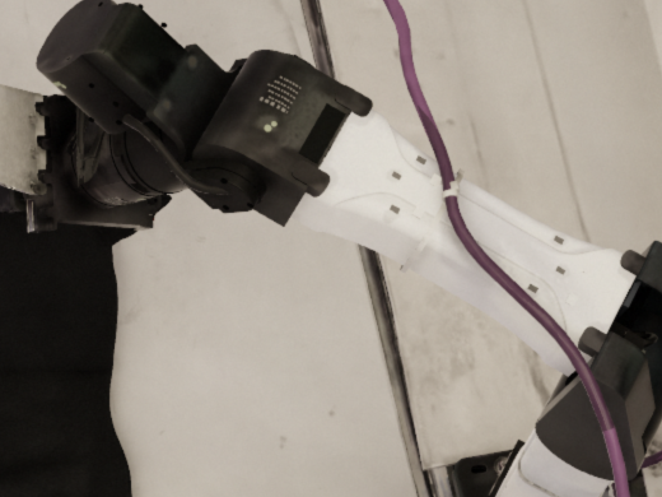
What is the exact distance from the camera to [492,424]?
6.833 feet

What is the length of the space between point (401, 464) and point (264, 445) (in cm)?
9.7

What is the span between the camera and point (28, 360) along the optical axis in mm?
2059

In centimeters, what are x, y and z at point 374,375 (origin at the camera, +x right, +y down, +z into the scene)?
(3.1, 9.0, 210.1)

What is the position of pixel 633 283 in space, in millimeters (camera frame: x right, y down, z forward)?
(164, 19, 1616)

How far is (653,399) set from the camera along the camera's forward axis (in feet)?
5.382

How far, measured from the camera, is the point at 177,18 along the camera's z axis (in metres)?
2.209

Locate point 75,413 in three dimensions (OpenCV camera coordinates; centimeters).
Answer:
(-17.8, 11.5, 205.6)

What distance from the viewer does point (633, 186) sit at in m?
2.170

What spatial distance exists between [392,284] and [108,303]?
0.702 ft

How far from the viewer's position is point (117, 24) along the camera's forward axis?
1.608 m

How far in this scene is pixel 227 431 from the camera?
2.075m

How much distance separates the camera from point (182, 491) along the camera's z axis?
2.054m

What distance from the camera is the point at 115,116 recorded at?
5.371ft
